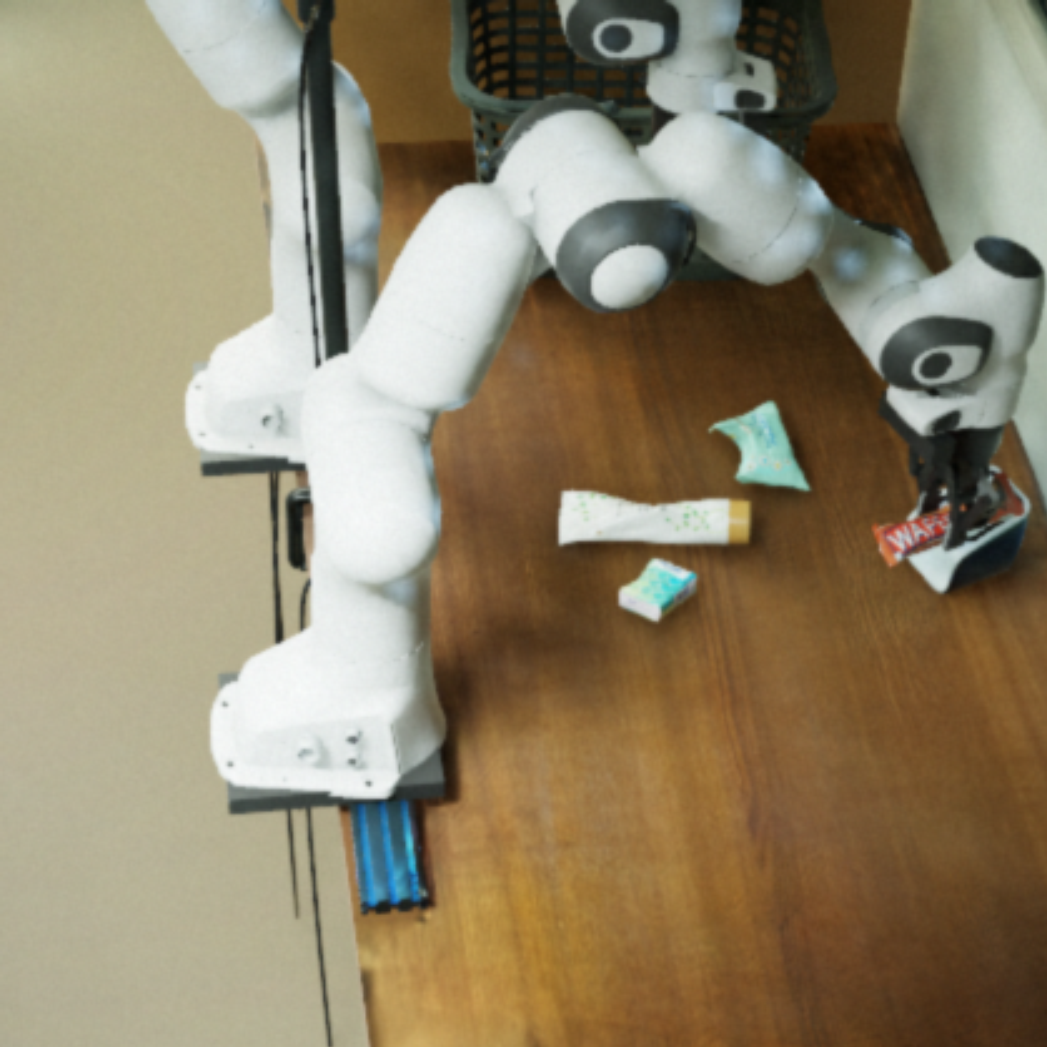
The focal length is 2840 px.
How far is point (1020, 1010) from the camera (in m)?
2.625
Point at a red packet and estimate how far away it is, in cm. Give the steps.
Position in the image: (918, 539)
Opposite edges: (879, 546), (944, 530)
Span in pixels = sqrt((944 - 879)**2 + (546 - 530)**2) = 67 px
True span ~ 6.9 cm
Distance = focal length * true span / span in pixels = 2840 * 6.9 / 67 = 292.5 cm
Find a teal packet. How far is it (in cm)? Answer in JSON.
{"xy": [767, 434], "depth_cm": 313.6}
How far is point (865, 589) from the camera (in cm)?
302.6
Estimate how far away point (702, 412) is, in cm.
321.8
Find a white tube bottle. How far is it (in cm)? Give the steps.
Position in the image: (612, 519)
Opposite edges: (559, 517), (750, 517)
Span in pixels = 750 - 559 = 191 px
True span ~ 20.7 cm
Distance = focal length * true span / span in pixels = 2840 * 20.7 / 191 = 307.8 cm
